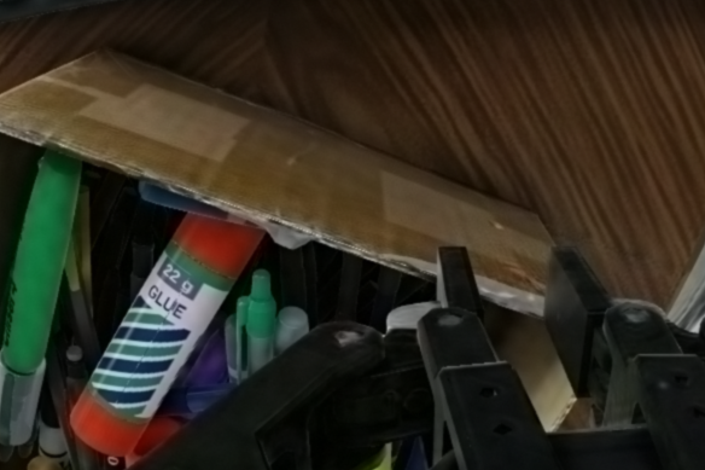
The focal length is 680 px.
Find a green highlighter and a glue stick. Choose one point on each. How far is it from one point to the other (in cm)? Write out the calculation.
Green highlighter: at (34, 317), depth ≈ 20.3 cm
Glue stick: at (162, 330), depth ≈ 21.3 cm
Difference across the image ≈ 4.3 cm
Depth difference = 21.3 - 20.3 = 1.0 cm
Total distance = √(difference across the image² + depth difference²) = √(4.3² + 1.0²) = 4.4 cm
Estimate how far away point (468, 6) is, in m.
0.257
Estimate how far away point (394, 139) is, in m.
0.276
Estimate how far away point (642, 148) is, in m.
0.280
